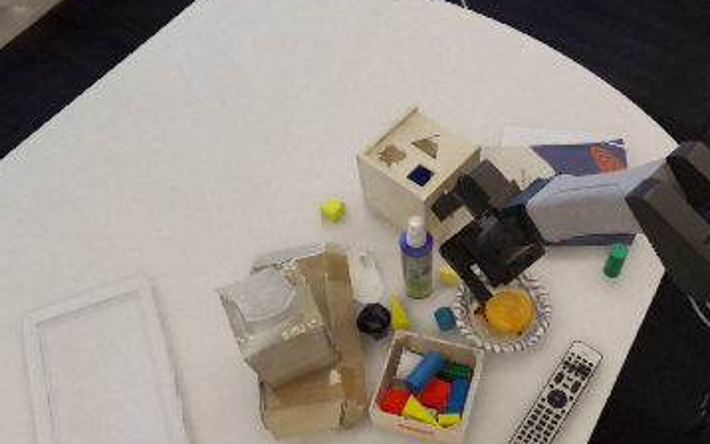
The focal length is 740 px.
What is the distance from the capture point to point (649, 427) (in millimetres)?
1737

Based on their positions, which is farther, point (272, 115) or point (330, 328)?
point (272, 115)

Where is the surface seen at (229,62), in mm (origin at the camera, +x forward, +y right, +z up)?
(1511, -241, 310)

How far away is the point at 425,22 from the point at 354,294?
24.99 inches

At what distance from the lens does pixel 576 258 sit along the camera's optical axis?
1.179 m

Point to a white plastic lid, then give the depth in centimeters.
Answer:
(110, 357), 116.9 centimeters

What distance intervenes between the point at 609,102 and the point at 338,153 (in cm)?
51.5

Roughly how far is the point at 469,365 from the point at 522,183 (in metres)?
0.337

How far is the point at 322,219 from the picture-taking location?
4.192ft

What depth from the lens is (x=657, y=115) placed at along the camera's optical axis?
2282mm

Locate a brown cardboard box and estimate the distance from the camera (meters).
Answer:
[292, 417], 1.034 meters

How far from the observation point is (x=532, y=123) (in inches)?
53.02

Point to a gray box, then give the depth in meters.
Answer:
[306, 349], 1.000 meters

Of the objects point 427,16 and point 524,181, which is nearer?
point 524,181

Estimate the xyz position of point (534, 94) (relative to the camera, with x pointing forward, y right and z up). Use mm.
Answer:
(1386, 340, 242)

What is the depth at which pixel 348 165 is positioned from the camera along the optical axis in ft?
4.386

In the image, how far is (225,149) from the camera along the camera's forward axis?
1.387 metres

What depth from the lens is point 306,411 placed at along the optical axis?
1035mm

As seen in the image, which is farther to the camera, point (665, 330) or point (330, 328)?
point (665, 330)

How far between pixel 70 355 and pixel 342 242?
0.452m
